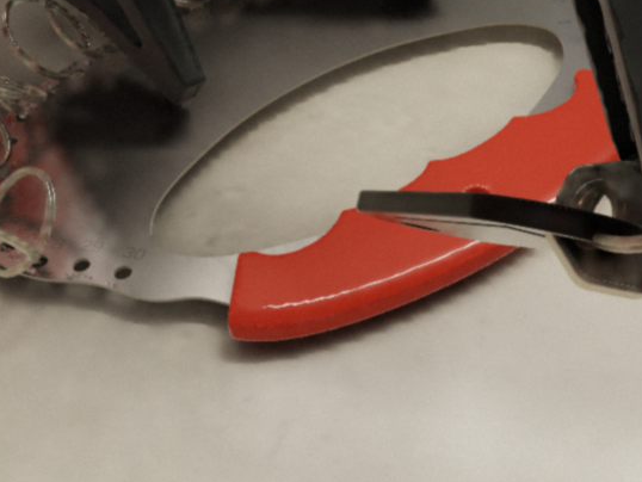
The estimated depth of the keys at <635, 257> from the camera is 101 mm.
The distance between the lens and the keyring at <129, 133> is 247 mm.
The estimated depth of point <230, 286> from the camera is 208 mm.
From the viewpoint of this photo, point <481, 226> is 109 mm away.
